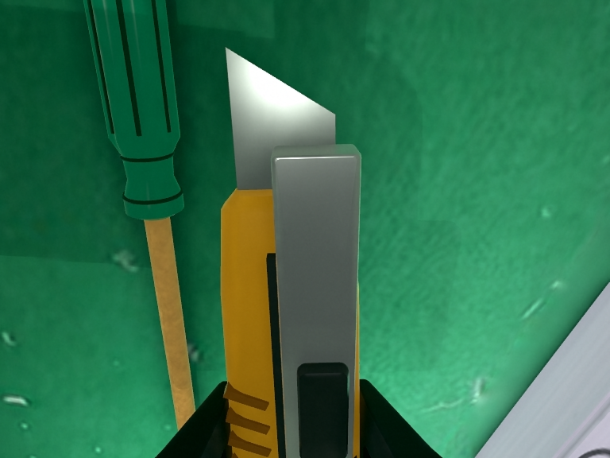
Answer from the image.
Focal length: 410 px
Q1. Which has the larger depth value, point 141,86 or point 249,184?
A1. Point 141,86.

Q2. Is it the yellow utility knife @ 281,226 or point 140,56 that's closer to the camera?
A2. The yellow utility knife @ 281,226.

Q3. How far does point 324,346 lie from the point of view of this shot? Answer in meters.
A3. 0.077 metres.

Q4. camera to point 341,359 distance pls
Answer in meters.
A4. 0.078 metres.

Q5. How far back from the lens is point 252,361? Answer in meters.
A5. 0.080 metres.

